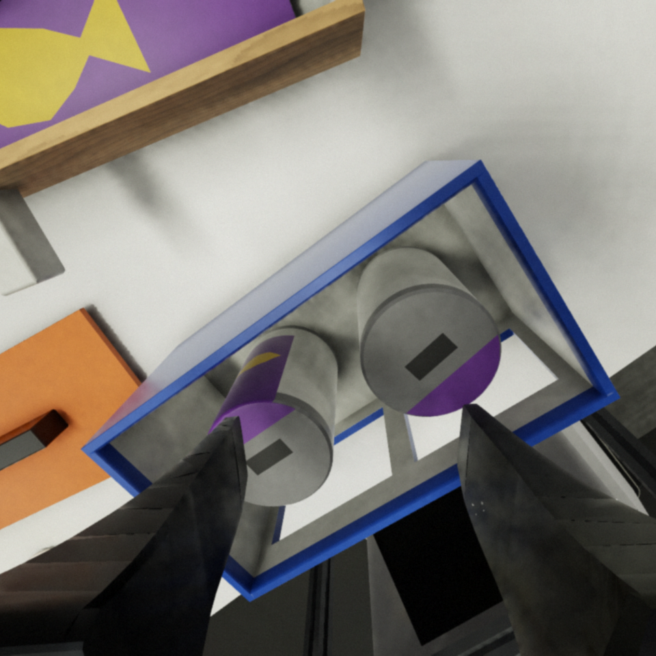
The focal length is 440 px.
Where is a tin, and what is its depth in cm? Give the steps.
Location: (402, 309)
Edge pixels: (366, 383), (467, 289)
Apparent span = sqrt((467 - 366)^2 + (383 - 289)^2) = 138 px
Physical span: about 4.3 cm
Depth = focal length * physical span / apparent span = 440 * 4.3 / 138 = 13.7 cm
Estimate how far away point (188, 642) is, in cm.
7.9
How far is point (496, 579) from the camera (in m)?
0.097
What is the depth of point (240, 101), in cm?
13.6
